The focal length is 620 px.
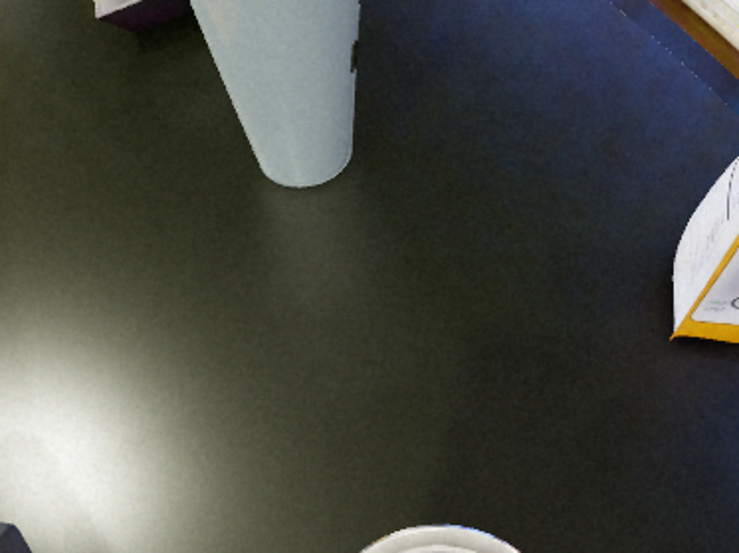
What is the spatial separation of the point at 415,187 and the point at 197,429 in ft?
0.592

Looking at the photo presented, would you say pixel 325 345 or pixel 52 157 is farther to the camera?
pixel 52 157

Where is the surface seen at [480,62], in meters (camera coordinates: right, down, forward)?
(0.076, -0.153, 0.415)

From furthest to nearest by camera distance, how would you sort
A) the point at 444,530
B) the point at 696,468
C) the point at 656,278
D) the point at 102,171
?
the point at 102,171 → the point at 656,278 → the point at 696,468 → the point at 444,530

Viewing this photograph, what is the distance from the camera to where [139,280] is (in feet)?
1.089

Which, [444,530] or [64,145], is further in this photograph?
[64,145]

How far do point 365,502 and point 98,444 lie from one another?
0.137 meters

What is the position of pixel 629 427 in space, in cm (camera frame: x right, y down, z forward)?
(12.3, 7.2, 26.9)

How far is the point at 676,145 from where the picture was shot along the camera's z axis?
1.200 feet

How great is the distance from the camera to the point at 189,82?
1.386 ft

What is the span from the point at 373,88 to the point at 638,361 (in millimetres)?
246

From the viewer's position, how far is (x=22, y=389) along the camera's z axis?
0.300 metres

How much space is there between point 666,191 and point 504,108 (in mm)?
118

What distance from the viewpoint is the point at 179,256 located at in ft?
1.111

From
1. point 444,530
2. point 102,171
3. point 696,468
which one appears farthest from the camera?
point 102,171

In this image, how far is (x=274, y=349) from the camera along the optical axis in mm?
304

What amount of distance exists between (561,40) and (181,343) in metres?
0.343

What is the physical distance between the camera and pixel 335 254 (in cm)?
33.2

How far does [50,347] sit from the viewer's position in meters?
0.313

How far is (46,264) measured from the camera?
344mm

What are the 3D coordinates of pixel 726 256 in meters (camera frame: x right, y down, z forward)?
(0.145, -0.010, 0.222)

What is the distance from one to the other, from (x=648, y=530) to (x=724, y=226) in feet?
0.458

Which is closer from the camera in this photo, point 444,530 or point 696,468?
point 444,530
